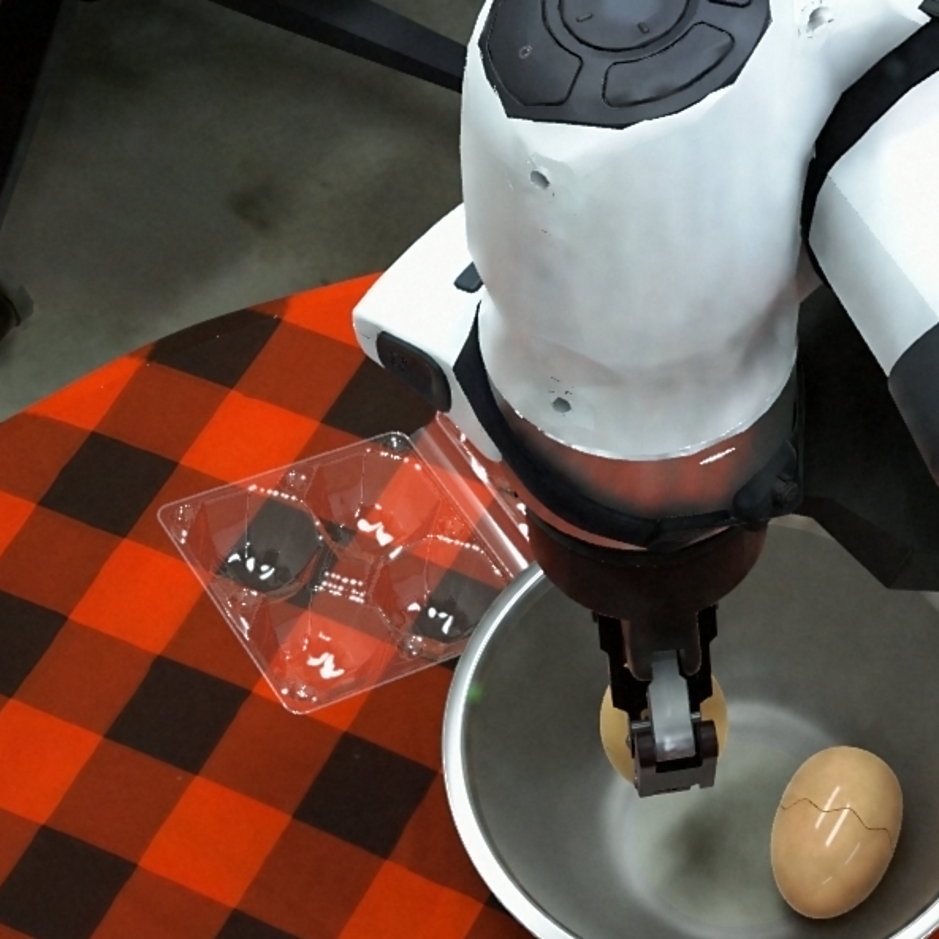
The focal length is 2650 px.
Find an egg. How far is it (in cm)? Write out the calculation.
Location: (816, 830)
Opposite edges: (807, 916), (862, 749)
Apparent span = √((862 - 807)² + (916 - 749)²) = 176 px
Real span ≈ 6.2 cm
Depth = focal length · real span / apparent span = 2650 · 6.2 / 176 = 93.4 cm
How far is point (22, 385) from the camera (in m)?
2.007
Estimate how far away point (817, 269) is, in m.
0.700
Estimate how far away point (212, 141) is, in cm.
214.7
